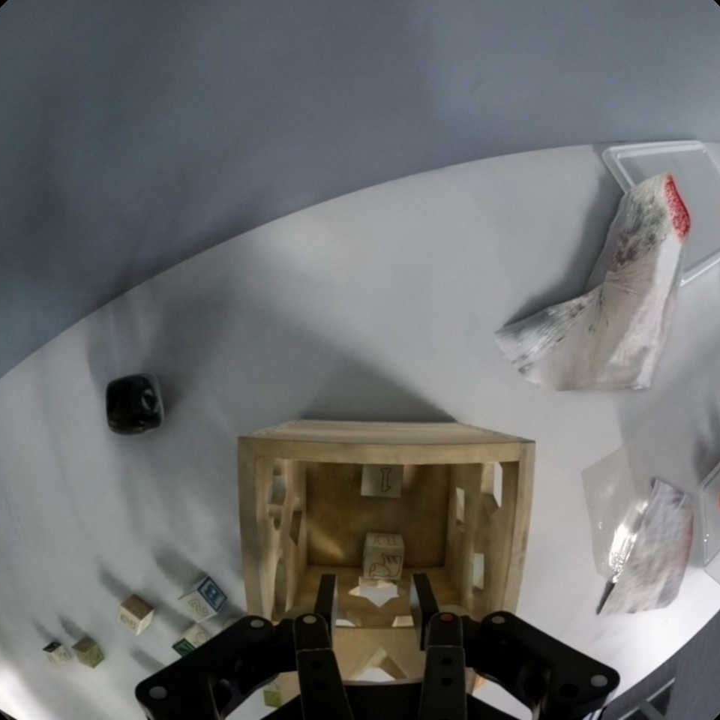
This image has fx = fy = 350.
From the end effector fingertips to the cube near [385, 557] it is 104 mm.
From the end effector fingertips to the clear plastic tub near [718, 499] it is 424 mm.
From the end effector fingertips to the crumpled whitish bag near [574, 332] it is 273 mm.
From the end effector fingertips to the crumpled paper near [652, 567] it is 386 mm.
From the end effector fingertips to the letter cube near [129, 616] it is 311 mm.
From the end effector fingertips to the spot at pixel [517, 172] it is 395 mm.
To aim the arm at the spot at pixel [407, 373], jog it 33 mm right and 114 mm up.
